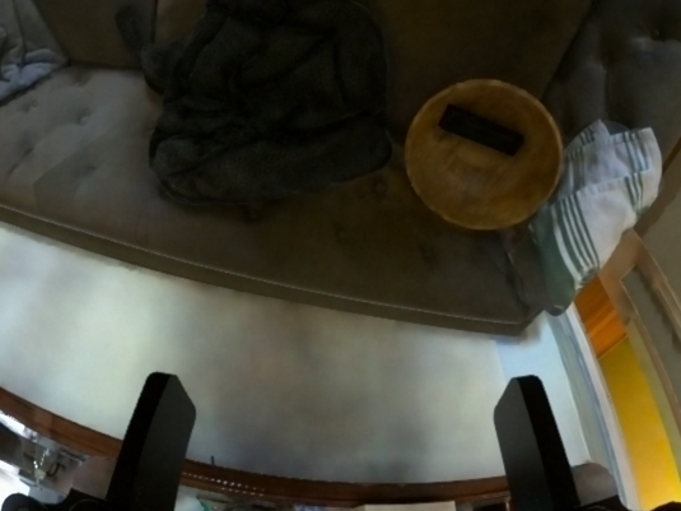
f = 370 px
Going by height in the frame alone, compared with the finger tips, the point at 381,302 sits higher.
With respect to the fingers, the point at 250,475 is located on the left.
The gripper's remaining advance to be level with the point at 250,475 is 8 centimeters.
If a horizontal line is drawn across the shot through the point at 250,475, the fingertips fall above it.
